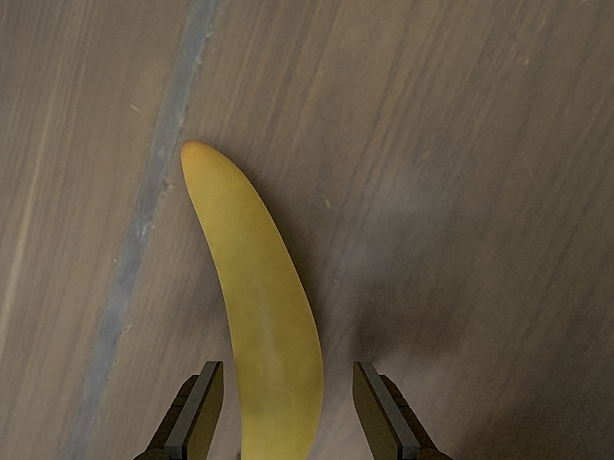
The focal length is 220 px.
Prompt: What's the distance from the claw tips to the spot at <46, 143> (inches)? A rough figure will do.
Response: around 9 in

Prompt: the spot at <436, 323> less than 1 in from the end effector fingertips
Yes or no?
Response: no

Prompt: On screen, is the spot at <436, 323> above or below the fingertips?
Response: above

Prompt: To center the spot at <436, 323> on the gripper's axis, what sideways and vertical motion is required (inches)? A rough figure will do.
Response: right 3 in, up 1 in

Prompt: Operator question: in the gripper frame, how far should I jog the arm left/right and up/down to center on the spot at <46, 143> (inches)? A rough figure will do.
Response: left 7 in, up 5 in

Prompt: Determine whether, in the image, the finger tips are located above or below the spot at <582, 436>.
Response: above

